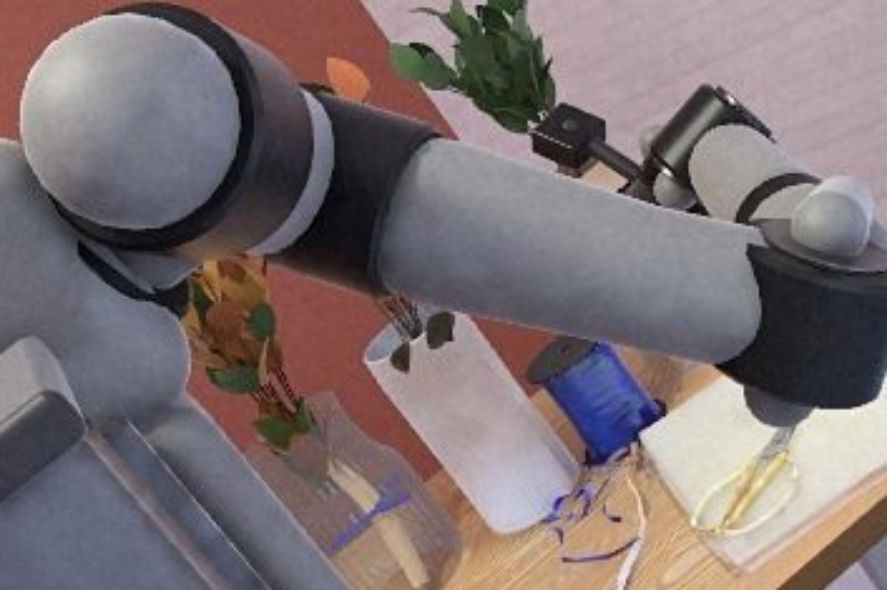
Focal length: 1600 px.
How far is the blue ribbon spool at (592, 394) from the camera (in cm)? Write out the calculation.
Physical span ≈ 7.0 cm
Endpoints: (567, 419), (625, 364)
Span in the image = √((625 − 567)² + (419 − 364)²) = 80 px
Depth = focal length × physical span ÷ span in the image = 1600 × 7.0 ÷ 80 = 140.0 cm
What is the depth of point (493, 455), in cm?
138.3
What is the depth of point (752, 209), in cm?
85.8
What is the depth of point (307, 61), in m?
2.38
